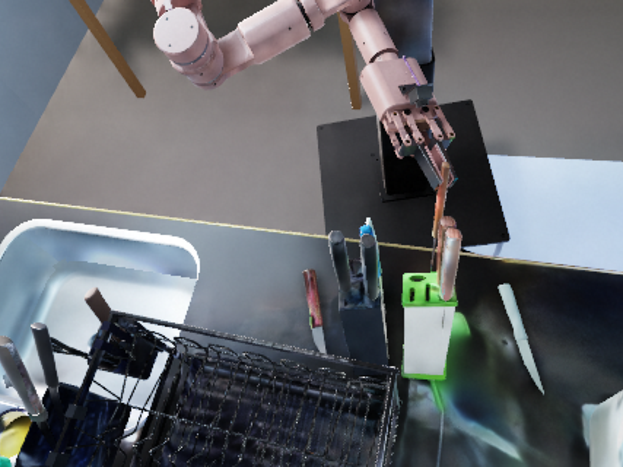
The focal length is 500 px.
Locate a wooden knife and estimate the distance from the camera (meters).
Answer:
(442, 196), 0.669 meters

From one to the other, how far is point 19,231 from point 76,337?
280 millimetres

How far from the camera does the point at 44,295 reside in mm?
1231

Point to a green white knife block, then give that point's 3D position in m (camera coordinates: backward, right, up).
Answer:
[420, 330], at (-0.752, 0.163, -0.144)

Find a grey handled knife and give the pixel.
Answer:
[525, 350]

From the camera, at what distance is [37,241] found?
3.881 feet

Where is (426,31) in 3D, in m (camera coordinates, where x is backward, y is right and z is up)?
(-1.097, 0.251, 0.439)

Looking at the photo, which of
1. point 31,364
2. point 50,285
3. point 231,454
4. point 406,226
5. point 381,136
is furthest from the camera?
point 406,226

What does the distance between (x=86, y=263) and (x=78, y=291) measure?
71 mm

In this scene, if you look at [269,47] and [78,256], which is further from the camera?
[78,256]

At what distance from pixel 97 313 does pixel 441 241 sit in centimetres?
50.4

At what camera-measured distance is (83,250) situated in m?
1.208

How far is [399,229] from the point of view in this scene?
163.5 cm

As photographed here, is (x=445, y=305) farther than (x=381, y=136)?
No

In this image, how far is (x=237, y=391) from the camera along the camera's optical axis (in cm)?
89.9

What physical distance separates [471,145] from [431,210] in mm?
290

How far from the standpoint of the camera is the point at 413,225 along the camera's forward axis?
5.357ft

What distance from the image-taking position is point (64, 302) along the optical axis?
1.226 m

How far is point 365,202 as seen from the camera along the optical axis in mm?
1702

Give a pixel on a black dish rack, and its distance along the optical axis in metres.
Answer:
(396, 404), 0.759 metres

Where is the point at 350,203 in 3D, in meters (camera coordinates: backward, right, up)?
(-1.709, 0.134, 0.101)
